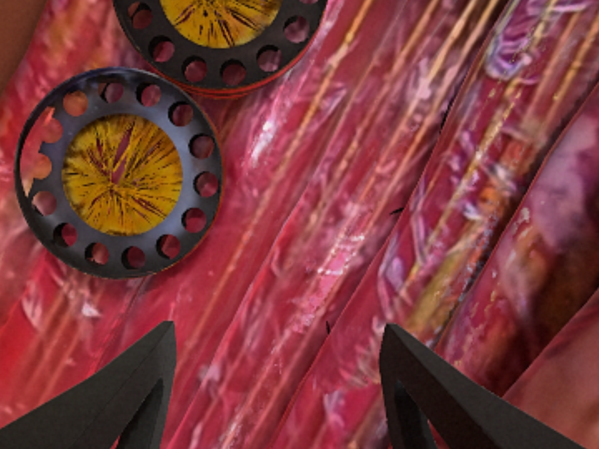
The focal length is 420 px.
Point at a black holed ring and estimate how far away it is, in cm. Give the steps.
Location: (115, 271)
Opposite edges: (43, 97), (195, 249)
Apparent size = √((195 - 43)² + (249 - 97)²) = 215 px
True size ≈ 16.9 cm
Distance from the camera = focal length · true size / apparent size = 420 · 16.9 / 215 = 33.0 cm
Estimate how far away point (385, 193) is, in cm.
34.0
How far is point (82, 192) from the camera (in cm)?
34.2
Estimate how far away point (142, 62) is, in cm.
35.2
